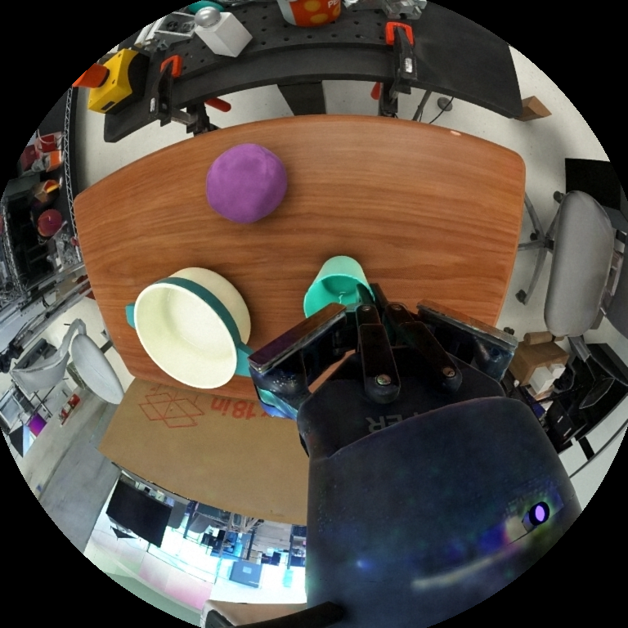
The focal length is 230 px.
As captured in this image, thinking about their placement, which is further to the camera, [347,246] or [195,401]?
[195,401]

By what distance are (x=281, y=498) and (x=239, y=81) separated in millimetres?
501

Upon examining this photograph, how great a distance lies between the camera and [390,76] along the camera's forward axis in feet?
0.456

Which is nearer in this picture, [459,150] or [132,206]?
[459,150]

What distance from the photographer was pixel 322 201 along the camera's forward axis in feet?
0.595

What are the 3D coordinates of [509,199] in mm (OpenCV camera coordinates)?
(196, -116, 151)

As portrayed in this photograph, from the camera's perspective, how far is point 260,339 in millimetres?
259

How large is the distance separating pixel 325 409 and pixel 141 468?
1.268ft

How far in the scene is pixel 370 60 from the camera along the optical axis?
131 millimetres

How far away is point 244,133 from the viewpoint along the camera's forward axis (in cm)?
15.3

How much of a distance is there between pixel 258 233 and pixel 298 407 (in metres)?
0.169

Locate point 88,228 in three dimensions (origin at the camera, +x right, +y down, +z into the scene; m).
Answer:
(-0.325, -0.123, 0.200)

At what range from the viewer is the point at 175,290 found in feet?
0.767

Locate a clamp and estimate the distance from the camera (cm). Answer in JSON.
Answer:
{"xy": [162, 111], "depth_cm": 14.3}

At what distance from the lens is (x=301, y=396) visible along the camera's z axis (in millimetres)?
83

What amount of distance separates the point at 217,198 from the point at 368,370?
14.8 centimetres

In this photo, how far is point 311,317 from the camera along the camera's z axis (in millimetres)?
111

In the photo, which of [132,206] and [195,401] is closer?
[132,206]

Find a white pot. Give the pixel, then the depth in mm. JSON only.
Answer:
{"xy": [209, 350], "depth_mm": 271}
